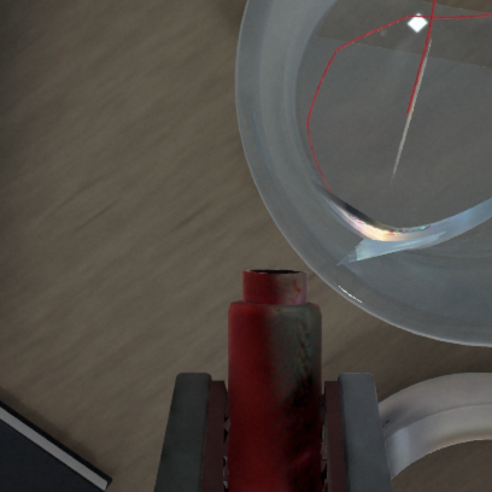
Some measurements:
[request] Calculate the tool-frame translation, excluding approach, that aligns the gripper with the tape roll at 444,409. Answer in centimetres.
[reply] Go 4.7 centimetres to the right and 8.0 centimetres down.
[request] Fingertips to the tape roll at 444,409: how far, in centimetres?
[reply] 13.2 centimetres, roughly.
